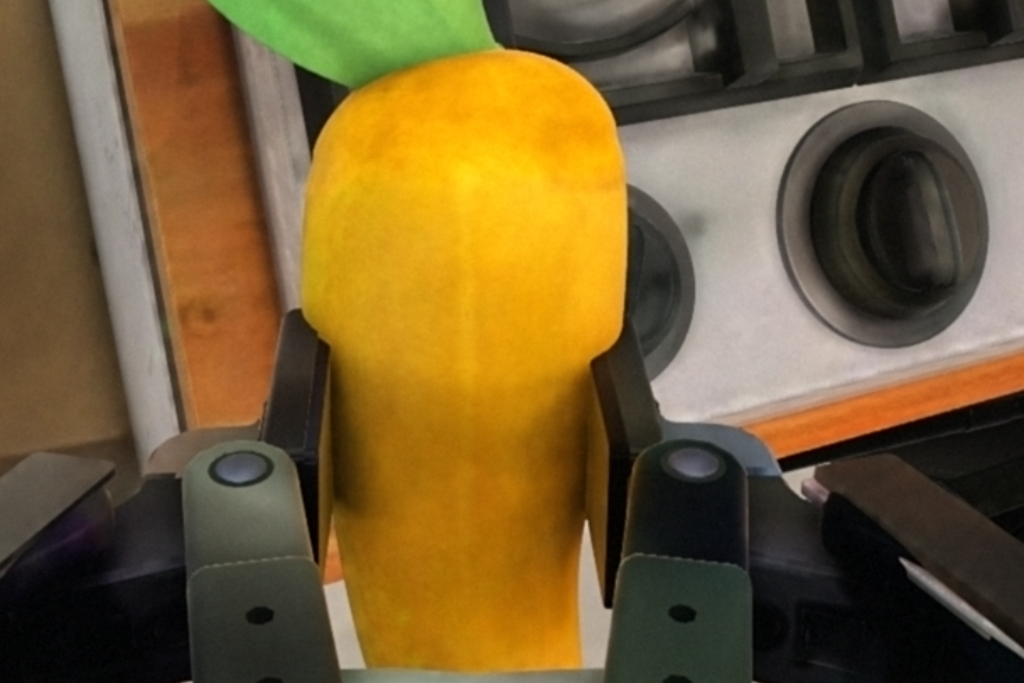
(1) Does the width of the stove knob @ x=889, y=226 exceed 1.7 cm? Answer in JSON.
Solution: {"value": true}
